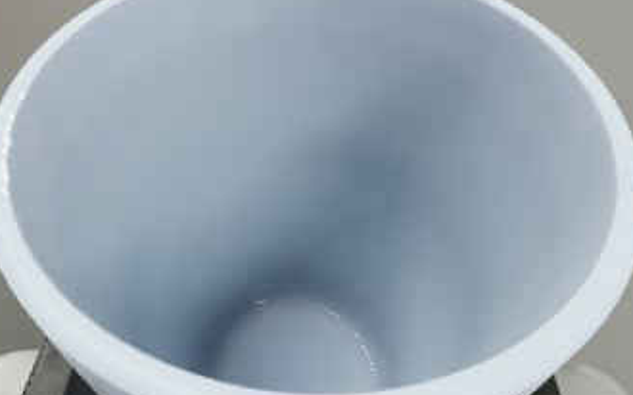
In this image, is the light blue cup at (269, 204) over 20 cm away from the camera? Write 1 for yes and 0 for no.
0
Is it the case that the point at (353, 374) lies farther from the camera than the point at (509, 14)? Write 1 for yes and 0 for no.
1
What is the true 3D distance from the light blue cup at (269, 204) to the point at (488, 22)? Answer in a sentence.
distance from the light blue cup at (269, 204) to the point at (488, 22) is roughly 7.4 cm
What's the distance from my viewpoint to the point at (292, 150)? Answer in a sentence.
In camera coordinates, the point at (292, 150) has a depth of 12.3 cm.
Is the point at (152, 119) at a shallower depth than the point at (165, 384)? Write 1 for yes and 0 for no.
0
In this picture, how far from the camera is the point at (421, 234)? Answer in a sentence.
The point at (421, 234) lies at roughly 12.2 cm from the camera.
Has the point at (488, 22) got more than 5 cm of space between it and the camera? Write 1 for yes and 0 for no.
1
Straight-line distance, the point at (152, 119) to the point at (353, 374)? Answer in a sentence.
Measured point to point, the point at (152, 119) and the point at (353, 374) are 8.9 cm apart.
